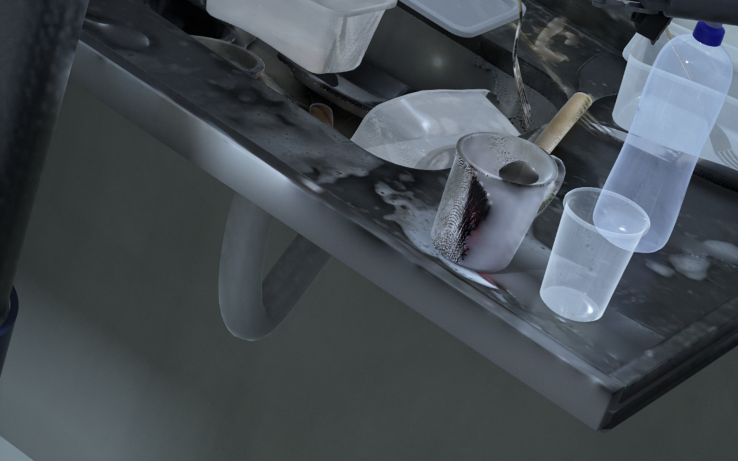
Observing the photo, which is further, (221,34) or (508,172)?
(221,34)

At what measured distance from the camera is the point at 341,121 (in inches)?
106.43

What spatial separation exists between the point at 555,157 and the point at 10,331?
0.482 metres

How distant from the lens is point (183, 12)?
2.764 meters

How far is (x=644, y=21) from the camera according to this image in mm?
2240

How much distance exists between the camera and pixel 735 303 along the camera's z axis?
2.365 m

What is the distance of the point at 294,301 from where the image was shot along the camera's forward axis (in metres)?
2.868

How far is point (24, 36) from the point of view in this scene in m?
2.108

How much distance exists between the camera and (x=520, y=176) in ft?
7.345

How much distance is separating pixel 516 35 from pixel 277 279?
0.679m

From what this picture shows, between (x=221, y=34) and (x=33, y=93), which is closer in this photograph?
(x=33, y=93)

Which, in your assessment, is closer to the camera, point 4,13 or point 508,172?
point 4,13

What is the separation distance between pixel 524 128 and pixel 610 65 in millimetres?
105

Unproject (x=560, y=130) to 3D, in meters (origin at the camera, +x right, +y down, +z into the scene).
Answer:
(0.176, -0.092, 2.539)

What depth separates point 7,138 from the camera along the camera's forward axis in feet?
7.085

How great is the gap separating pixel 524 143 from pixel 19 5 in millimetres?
472

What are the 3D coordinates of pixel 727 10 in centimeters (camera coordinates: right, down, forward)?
(28.6, -17.5, 219.9)
